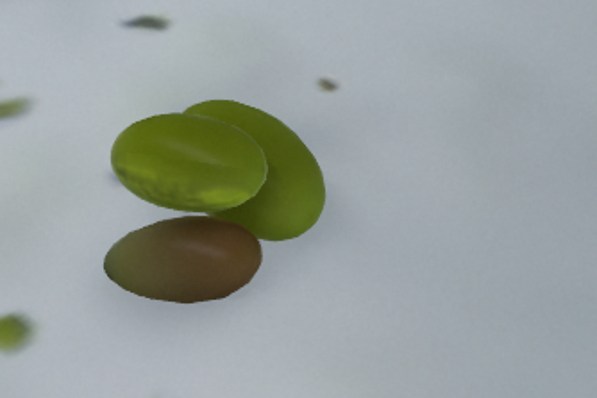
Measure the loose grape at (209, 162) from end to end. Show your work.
Real size ~ 2.4 cm
Endpoints: (111, 162), (265, 162)
Size in pixels = 265 - 111 = 154 px
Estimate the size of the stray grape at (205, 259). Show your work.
Real size ~ 2.6 cm
Endpoints: (104, 259), (262, 259)
Size in pixels = 262 - 104 = 158 px
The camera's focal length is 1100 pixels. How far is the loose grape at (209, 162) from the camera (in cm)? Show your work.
Depth = focal length * real size / size in pixels = 1100 * 2.4 / 154 = 17.1 cm
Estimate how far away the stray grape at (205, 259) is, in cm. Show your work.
Depth = focal length * real size / size in pixels = 1100 * 2.6 / 158 = 18.1 cm
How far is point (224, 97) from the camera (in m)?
0.215
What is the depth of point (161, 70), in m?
0.221
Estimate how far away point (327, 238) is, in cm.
18.7
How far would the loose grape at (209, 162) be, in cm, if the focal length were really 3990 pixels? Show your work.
Depth = focal length * real size / size in pixels = 3990 * 2.4 / 154 = 62.2 cm
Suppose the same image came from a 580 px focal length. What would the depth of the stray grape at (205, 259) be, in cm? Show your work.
Depth = focal length * real size / size in pixels = 580 * 2.6 / 158 = 9.5 cm
